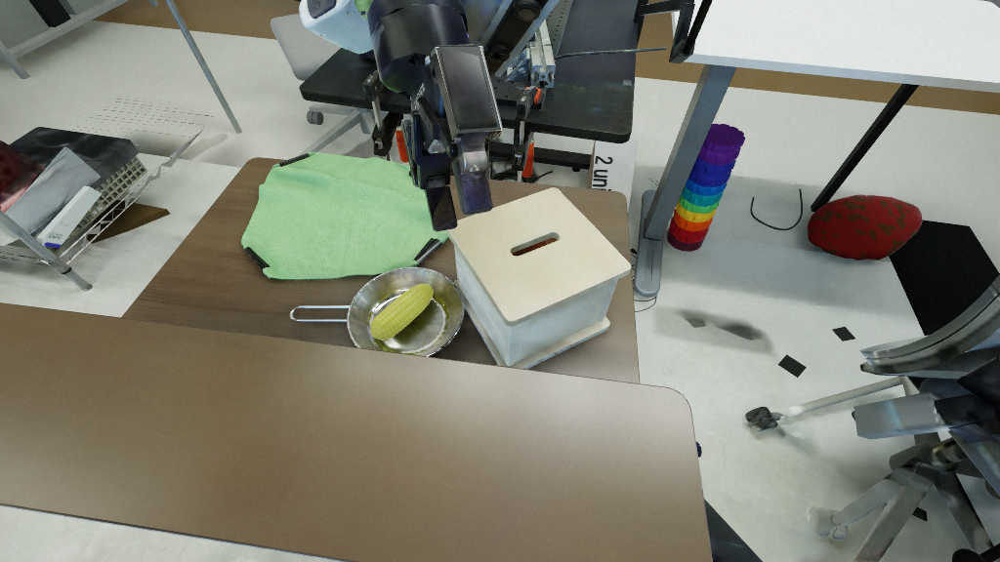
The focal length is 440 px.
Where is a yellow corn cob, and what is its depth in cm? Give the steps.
Pixel: (396, 316)
Opposite edges: (373, 336), (431, 287)
Size in the image = √((431 − 373)² + (336 − 287)²) = 76 px
Actual size ≈ 9.1 cm
Depth = focal length × actual size ÷ size in the image = 440 × 9.1 ÷ 76 = 52.7 cm
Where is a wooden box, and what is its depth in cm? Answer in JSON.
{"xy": [570, 298], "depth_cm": 42.8}
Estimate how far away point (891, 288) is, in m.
1.457
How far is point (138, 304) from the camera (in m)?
0.548
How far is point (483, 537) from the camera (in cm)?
28.5
